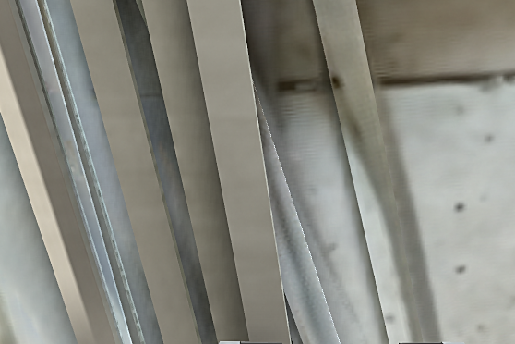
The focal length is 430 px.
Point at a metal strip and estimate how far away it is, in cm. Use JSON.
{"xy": [84, 305], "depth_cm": 13.6}
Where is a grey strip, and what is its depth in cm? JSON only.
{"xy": [382, 231], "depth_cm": 14.3}
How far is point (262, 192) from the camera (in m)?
0.109
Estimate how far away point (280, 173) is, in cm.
12.5
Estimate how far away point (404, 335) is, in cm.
15.4
